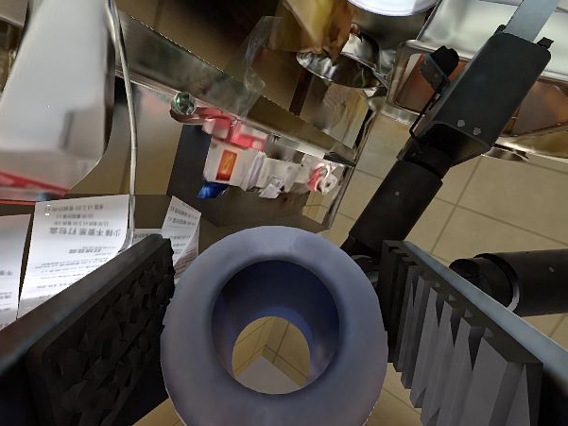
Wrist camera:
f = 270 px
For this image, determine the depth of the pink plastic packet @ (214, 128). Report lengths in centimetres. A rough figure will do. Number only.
39
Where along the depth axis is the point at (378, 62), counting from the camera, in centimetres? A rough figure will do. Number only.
66
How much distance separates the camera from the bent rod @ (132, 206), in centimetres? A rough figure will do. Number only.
21
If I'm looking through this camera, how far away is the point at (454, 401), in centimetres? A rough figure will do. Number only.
4
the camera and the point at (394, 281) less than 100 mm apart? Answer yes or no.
yes
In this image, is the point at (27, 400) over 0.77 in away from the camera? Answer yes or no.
yes
